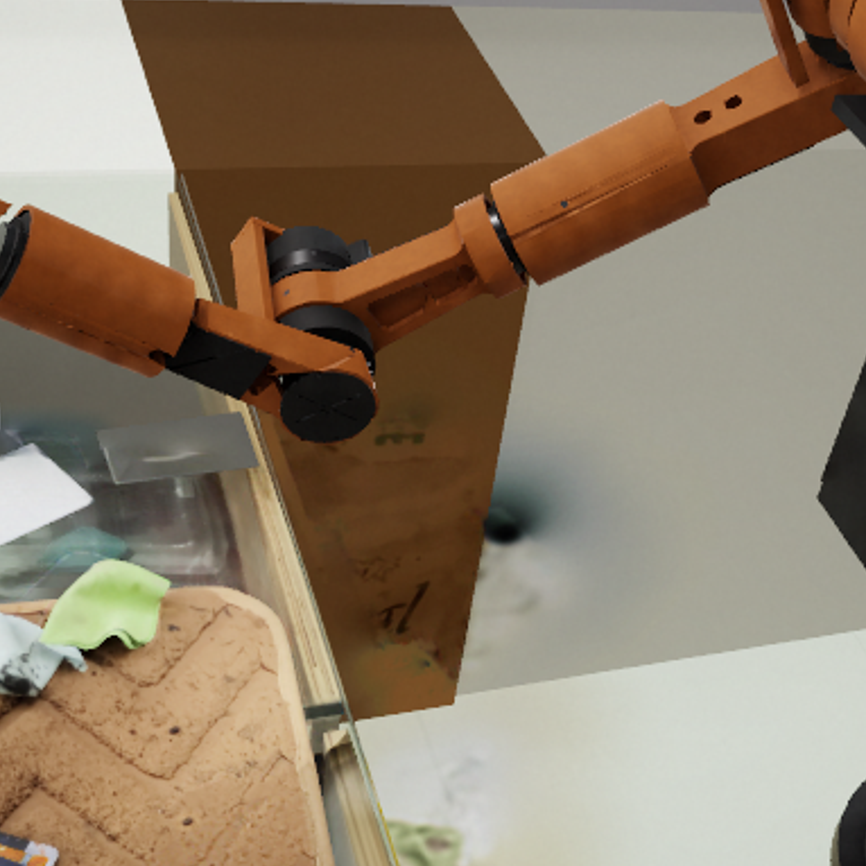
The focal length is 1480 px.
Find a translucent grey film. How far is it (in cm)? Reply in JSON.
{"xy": [172, 437], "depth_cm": 122.2}
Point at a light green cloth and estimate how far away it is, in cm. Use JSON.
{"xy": [98, 598], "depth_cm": 105.1}
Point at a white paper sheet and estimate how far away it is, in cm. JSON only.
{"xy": [37, 485], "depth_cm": 115.2}
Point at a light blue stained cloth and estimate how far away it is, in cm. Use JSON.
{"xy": [21, 652], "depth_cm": 99.5}
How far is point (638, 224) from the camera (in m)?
0.856
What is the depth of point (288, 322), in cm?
86.4
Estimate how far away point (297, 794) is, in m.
0.978
